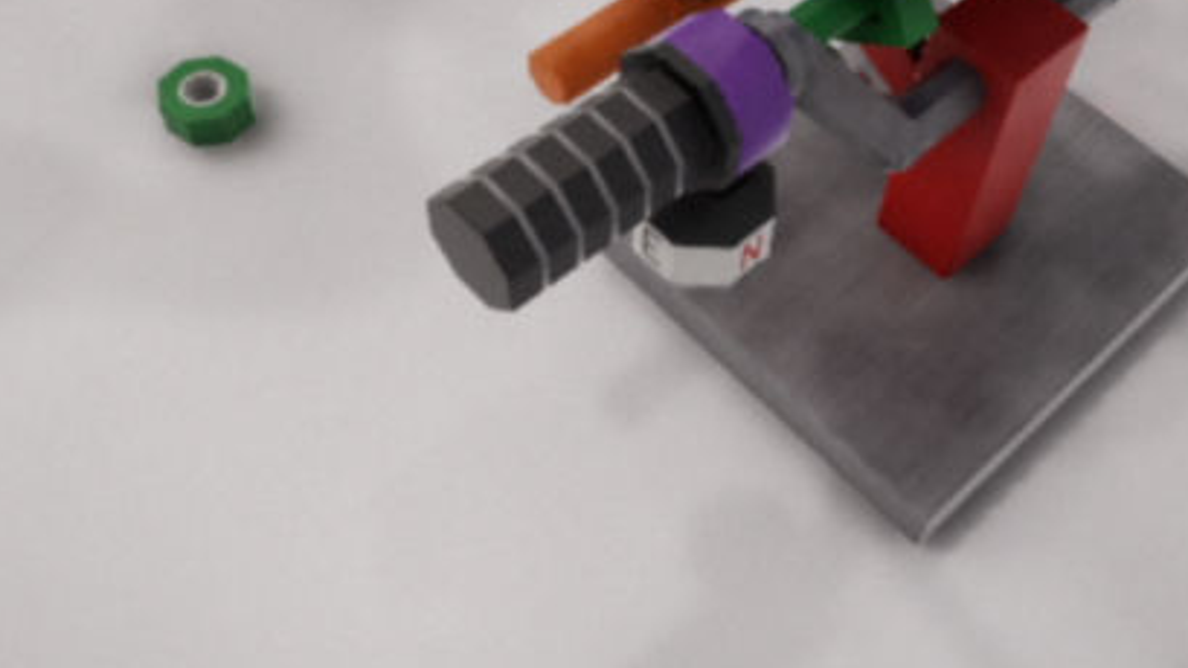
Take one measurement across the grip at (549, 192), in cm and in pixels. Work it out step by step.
Actual span ≈ 5.7 cm
Endpoints: (444, 255), (720, 92)
Span in pixels = √((720 − 444)² + (255 − 92)²) = 321 px
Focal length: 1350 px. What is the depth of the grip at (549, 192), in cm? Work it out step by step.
Depth = focal length × actual span ÷ span in pixels = 1350 × 5.7 ÷ 321 = 24.0 cm
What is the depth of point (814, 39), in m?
0.269
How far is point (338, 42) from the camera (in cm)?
44.5
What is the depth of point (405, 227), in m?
0.406
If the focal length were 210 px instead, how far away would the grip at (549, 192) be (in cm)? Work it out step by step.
Depth = focal length × actual span ÷ span in pixels = 210 × 5.7 ÷ 321 = 3.7 cm
